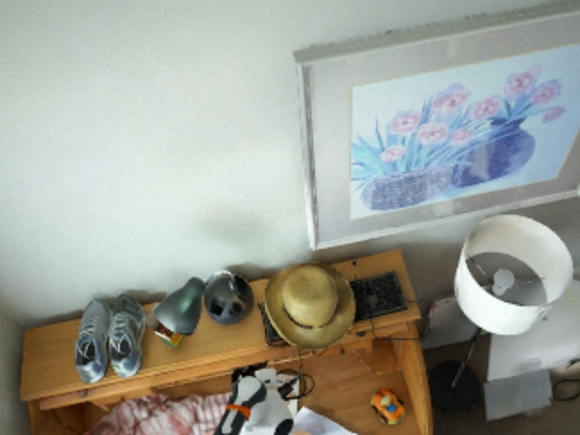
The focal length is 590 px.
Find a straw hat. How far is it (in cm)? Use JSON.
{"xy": [324, 317], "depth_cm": 177.6}
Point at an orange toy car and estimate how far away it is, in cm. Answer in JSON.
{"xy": [389, 401], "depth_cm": 206.1}
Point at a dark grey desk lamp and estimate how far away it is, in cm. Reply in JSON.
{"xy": [237, 296], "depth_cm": 184.1}
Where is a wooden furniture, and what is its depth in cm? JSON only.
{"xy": [140, 385], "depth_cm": 185.0}
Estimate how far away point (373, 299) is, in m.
1.867
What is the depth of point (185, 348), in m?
1.851
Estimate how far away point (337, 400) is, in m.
2.131
